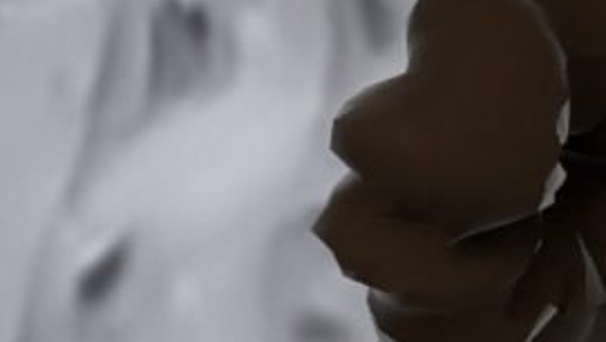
<question>Find the distance between the surface at <401, 235> and the camera. Tell me briefly.</question>
<answer>Roughly 12.6cm.</answer>
<question>Which has the larger depth value, the dark brown scrunchie seen at <506, 195> or the surface at <595, 197>? Tell me briefly.</question>
<answer>The surface at <595, 197> is farther.</answer>
<question>What's the z-distance of the surface at <390, 238> from the camera? Tell me briefly.</question>
<answer>Roughly 12.7cm from the viewpoint.</answer>
<question>What's the z-distance of the surface at <376, 269> from the camera? Tell me briefly.</question>
<answer>Its depth is about 12.6cm.</answer>
<question>Camera distance of the surface at <457, 103>? Tell me briefly.</question>
<answer>It's roughly 12.4cm from the lens.</answer>
<question>Please give distance of the surface at <457, 103> from the dark brown scrunchie seen at <506, 195>. Tell me briefly.</question>
<answer>~0.9cm</answer>
<question>From the camera, how far is the surface at <354, 130>? Tell me briefly.</question>
<answer>It's 12.7cm away.</answer>
<question>The surface at <410, 86> — depth? Tell me briefly.</question>
<answer>That's 12.9cm.</answer>
